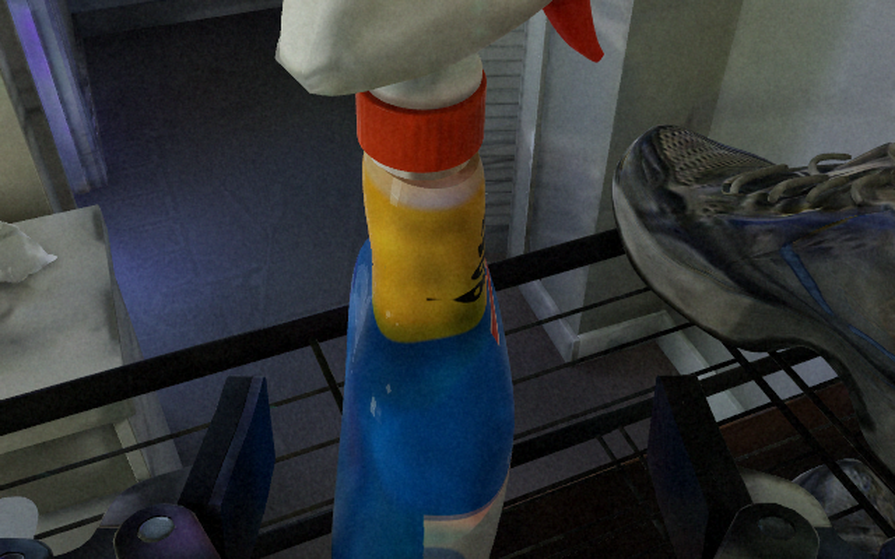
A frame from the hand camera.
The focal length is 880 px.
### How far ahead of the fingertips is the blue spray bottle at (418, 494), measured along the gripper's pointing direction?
5.4 cm

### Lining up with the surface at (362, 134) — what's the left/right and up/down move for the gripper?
left: 2.4 cm / up: 3.2 cm

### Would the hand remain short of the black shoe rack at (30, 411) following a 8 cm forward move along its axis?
yes

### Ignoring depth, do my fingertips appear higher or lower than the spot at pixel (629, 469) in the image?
higher

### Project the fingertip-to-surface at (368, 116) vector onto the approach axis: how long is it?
5.9 cm

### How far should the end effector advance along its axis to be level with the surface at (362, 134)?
6.4 cm

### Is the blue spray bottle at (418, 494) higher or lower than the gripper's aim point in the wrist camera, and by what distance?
down: 7.6 cm

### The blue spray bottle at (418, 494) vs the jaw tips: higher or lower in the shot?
lower

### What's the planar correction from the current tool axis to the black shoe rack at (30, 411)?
left: 19.2 cm / down: 13.7 cm

